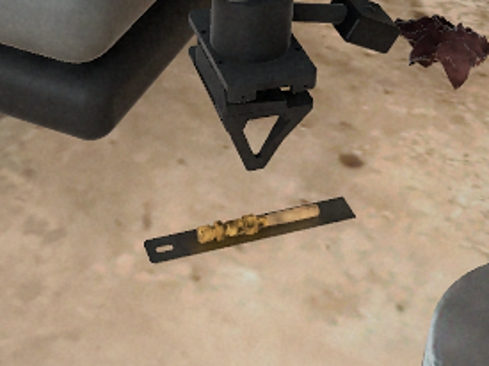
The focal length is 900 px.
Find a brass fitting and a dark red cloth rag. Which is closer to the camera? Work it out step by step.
Brass fitting: at (244, 226), depth: about 76.1 cm
Dark red cloth rag: at (450, 50), depth: about 93.0 cm
Compare the depths: 76.1 < 93.0
Closer: brass fitting
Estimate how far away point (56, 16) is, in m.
0.711
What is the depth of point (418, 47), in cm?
93.9
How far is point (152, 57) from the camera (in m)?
0.810
